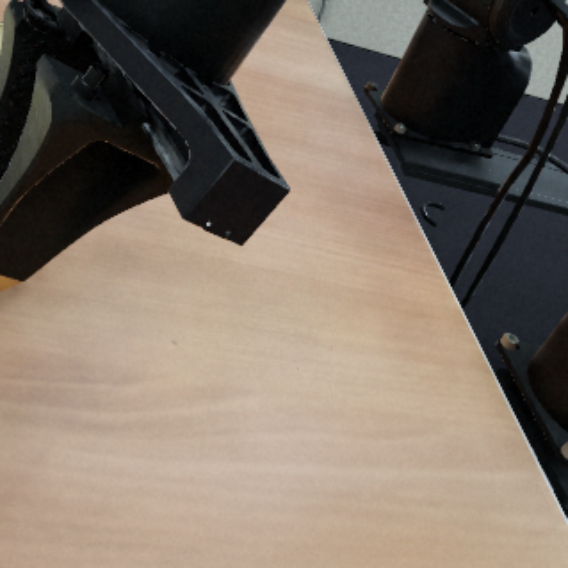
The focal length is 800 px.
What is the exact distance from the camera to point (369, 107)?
116.7 cm

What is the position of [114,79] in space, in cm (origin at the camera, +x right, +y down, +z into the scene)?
(-4.8, -5.8, 21.6)

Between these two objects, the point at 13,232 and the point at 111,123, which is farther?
the point at 13,232

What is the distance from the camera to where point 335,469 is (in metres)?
0.346

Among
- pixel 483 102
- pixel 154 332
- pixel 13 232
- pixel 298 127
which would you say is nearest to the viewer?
pixel 13 232

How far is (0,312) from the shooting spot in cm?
33.5

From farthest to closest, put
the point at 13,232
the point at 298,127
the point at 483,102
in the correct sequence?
the point at 483,102
the point at 298,127
the point at 13,232

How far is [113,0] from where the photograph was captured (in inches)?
7.92

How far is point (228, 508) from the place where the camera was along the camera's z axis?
1.015ft

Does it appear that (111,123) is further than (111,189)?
No

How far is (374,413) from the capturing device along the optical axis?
382mm

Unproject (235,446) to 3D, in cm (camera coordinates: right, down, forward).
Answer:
(-2.0, 6.5, 33.3)

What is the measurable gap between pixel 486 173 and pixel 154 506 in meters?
0.460

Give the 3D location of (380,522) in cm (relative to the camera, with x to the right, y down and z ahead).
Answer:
(3.7, 9.3, 33.4)

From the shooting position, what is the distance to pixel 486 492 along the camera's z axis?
37.2cm

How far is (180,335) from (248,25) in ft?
0.606

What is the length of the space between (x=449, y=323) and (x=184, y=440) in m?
0.196

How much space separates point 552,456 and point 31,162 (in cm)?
31.0

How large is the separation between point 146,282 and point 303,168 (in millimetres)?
190

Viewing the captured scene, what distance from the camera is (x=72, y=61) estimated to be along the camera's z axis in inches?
9.46

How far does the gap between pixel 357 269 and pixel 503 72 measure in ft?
0.832

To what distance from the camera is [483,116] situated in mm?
647
